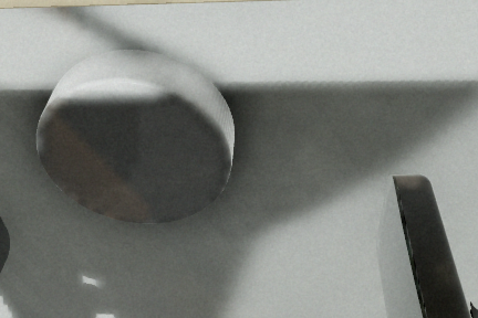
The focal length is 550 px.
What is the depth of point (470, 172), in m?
0.13
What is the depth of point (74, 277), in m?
0.16
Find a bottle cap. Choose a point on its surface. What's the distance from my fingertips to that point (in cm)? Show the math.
Where the fingertips would meet: at (192, 176), depth ≈ 10.9 cm
Bottle cap: at (156, 150), depth ≈ 11.4 cm
Ahead = object depth − fingertip depth = 11.4 − 10.9 = 0.5 cm
Right of the fingertips ≈ -0.8 cm
Down from the fingertips ≈ -0.5 cm
Total distance = √(ahead² + right² + down²) = √(0.5² + (-0.8)² + (-0.5)²) = 1.1 cm
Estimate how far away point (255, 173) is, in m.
0.13
